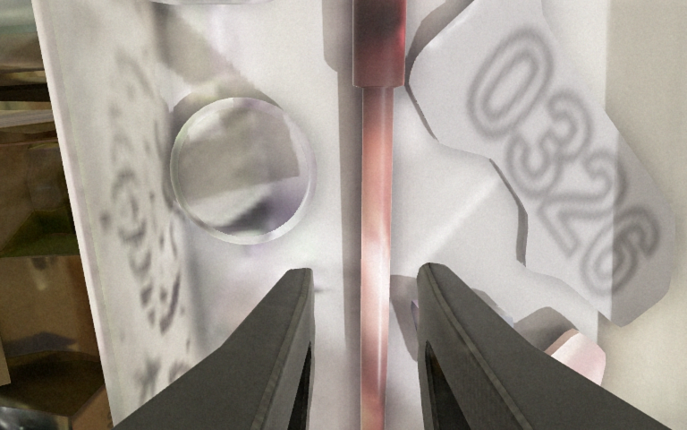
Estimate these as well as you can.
In this image, is the small round disc narrower than 3 inches?
yes
